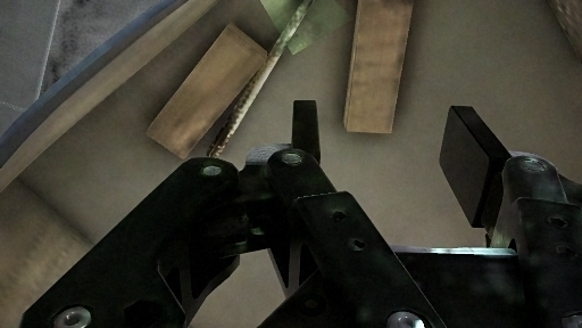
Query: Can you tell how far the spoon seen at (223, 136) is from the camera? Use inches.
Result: Close to 11.7 in.
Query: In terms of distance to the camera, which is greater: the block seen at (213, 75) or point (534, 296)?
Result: The block seen at (213, 75) sits farther back.
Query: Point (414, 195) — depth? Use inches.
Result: I'd estimate 12.7 in.
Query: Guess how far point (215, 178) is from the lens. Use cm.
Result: About 11.2 cm from the camera.
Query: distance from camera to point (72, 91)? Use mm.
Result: 185 mm.
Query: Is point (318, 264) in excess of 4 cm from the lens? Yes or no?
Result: Yes
